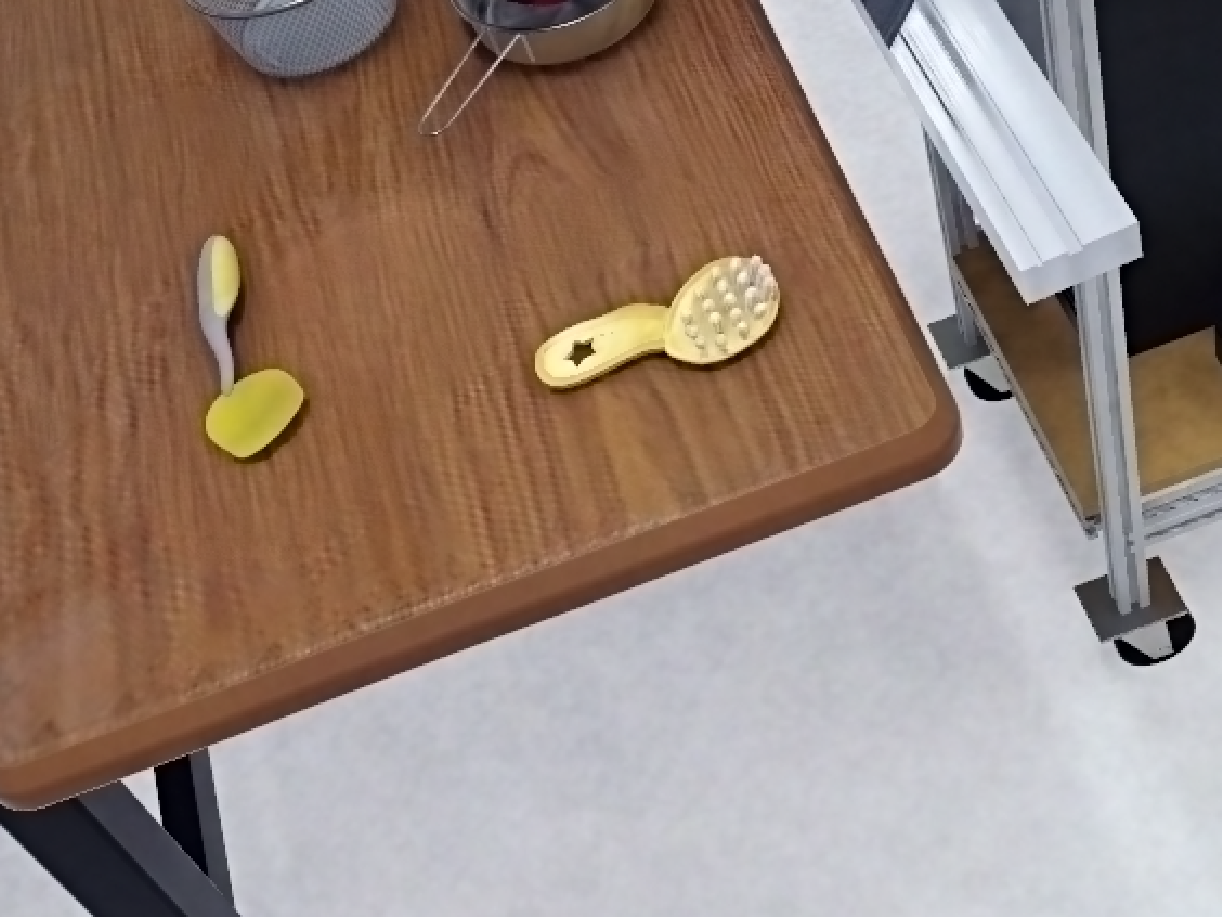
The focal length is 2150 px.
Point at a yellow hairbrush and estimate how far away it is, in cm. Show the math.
Location: (737, 311)
Edge pixels: (550, 387), (777, 284)
Apparent size = √((777 − 550)² + (387 − 284)²) = 249 px
Real size ≈ 10.1 cm
Depth = focal length × real size ÷ apparent size = 2150 × 10.1 ÷ 249 = 87.2 cm
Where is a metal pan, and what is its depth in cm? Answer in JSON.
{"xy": [603, 27], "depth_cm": 98.3}
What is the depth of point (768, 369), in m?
0.864
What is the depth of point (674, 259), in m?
0.912
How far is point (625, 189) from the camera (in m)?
0.944
